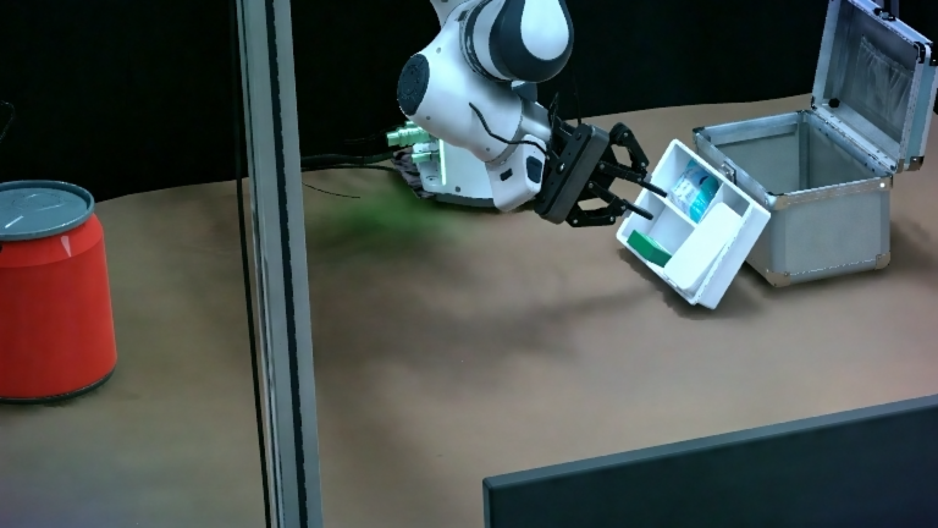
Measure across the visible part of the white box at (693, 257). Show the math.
Real size ≈ 11.7 cm
Endpoints: (675, 287), (725, 205)
Apparent size = √((725 - 675)² + (287 - 205)²) = 96 px
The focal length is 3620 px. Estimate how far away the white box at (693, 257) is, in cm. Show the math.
Distance = focal length × real size / apparent size = 3620 × 11.7 / 96 = 441.2 cm
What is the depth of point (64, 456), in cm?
398.6
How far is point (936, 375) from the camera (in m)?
4.085
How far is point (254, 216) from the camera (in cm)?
348.6
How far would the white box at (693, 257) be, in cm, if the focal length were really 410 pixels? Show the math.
Distance = focal length × real size / apparent size = 410 × 11.7 / 96 = 50.0 cm
